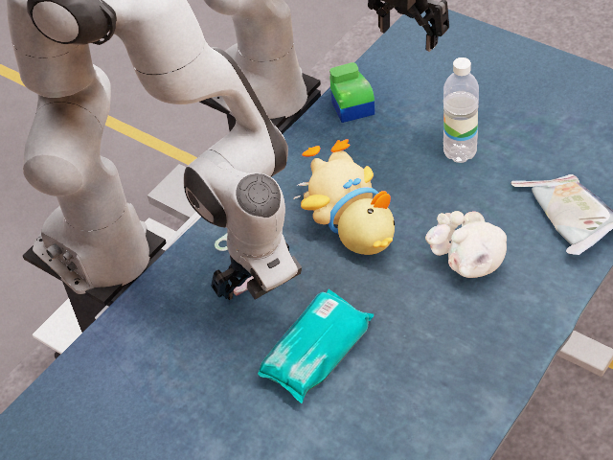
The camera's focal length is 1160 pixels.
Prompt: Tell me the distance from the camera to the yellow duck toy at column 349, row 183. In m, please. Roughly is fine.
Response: 2.0 metres

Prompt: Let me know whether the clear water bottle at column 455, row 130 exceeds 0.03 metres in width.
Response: yep

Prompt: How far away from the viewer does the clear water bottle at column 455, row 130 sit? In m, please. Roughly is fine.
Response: 2.1 metres

